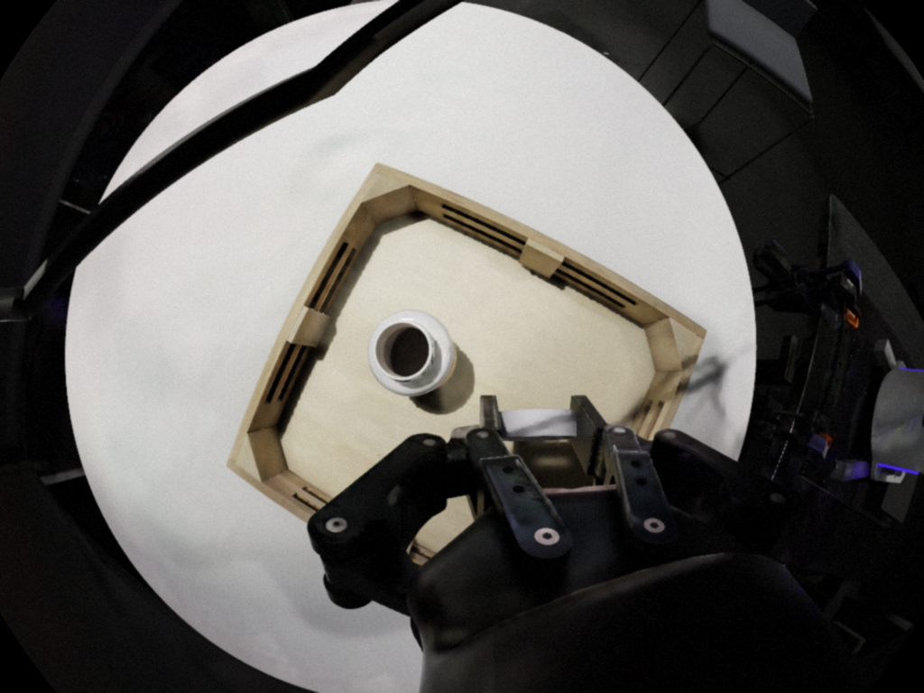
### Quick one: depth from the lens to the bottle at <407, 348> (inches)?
11.8

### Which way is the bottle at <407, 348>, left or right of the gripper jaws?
left

